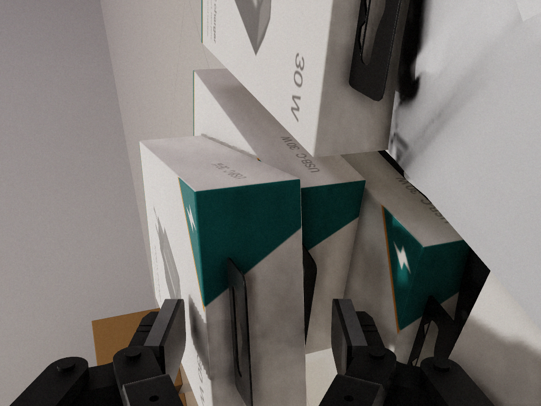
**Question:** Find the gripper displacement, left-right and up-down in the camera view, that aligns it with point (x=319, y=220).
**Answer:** right 0.025m and up 0.035m

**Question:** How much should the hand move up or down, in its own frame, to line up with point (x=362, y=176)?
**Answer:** up 0.051m

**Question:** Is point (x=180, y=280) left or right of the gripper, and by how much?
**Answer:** left 0.033m

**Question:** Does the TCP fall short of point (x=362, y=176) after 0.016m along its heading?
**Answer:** yes

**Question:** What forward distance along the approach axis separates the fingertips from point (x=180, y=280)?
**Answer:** ~0.019m

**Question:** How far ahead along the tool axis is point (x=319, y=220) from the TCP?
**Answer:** ~0.021m

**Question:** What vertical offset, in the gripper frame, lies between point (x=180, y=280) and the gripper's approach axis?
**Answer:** up 0.009m

